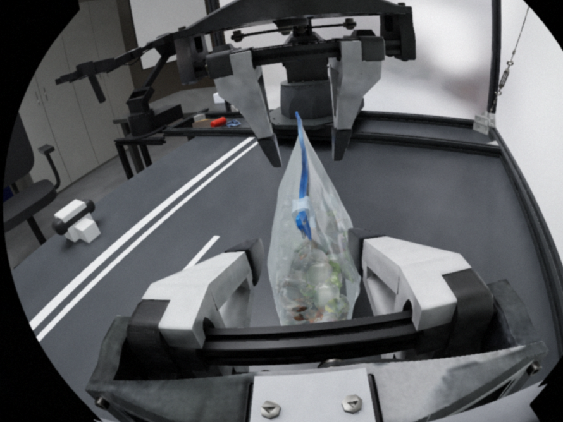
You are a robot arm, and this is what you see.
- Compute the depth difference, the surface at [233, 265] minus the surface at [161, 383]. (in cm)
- 5.9 cm.
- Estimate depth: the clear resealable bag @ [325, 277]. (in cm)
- 18.9 cm.
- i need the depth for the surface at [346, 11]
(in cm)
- 14.0 cm.
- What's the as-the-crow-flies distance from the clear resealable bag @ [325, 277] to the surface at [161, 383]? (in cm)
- 13.5 cm.
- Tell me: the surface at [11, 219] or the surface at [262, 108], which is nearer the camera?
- The surface at [262, 108].
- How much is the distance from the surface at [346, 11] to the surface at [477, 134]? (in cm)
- 61.6 cm.
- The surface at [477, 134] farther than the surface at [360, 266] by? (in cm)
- 43.4 cm.
